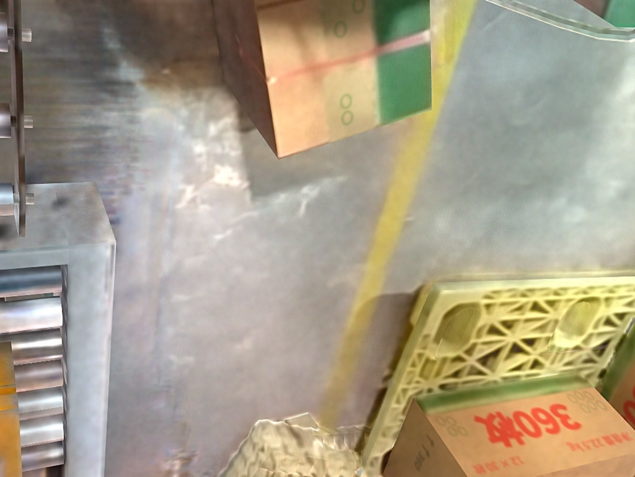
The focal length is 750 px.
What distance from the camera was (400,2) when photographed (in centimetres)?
112.6

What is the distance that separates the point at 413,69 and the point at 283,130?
0.235 metres

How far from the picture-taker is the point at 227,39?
4.199ft

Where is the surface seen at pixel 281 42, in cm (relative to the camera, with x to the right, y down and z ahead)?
(-5.2, -28.5, 108.9)

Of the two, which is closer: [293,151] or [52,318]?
[52,318]

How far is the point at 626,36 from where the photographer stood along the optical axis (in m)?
0.567

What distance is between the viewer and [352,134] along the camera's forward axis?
4.040ft

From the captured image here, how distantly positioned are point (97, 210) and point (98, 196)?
24 mm

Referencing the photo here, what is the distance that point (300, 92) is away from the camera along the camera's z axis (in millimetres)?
1145

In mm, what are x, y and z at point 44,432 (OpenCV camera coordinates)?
(-277, 196, 759)

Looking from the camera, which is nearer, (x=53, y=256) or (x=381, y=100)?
(x=53, y=256)

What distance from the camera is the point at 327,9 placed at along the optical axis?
1084mm

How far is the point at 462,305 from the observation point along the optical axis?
6.265 ft

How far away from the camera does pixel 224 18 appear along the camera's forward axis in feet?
4.140

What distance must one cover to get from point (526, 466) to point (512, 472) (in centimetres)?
5.2

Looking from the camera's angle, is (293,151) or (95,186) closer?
(95,186)

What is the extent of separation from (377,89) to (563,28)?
596 millimetres

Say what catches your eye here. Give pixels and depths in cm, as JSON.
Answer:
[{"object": "thin pale strip", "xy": [545, 16], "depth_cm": 62.9}, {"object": "metal conveyor roller", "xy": [15, 318], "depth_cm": 66.7}, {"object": "grey roller conveyor", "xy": [18, 195], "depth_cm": 60.4}]
